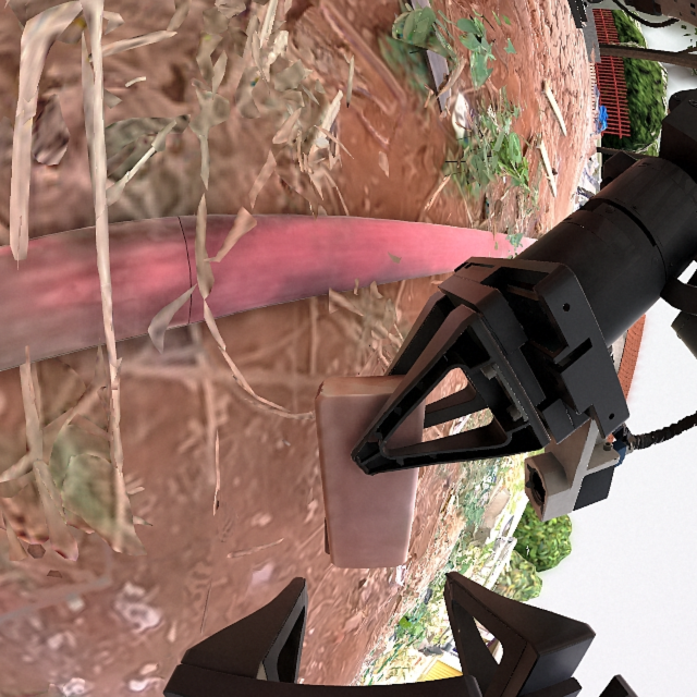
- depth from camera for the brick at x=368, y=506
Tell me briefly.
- That's 148mm.
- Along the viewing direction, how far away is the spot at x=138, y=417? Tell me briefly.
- Looks like 121mm.
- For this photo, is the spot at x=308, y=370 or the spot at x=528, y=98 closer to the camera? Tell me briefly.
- Should be the spot at x=308, y=370.
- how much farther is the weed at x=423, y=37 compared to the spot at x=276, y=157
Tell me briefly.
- 26mm farther.
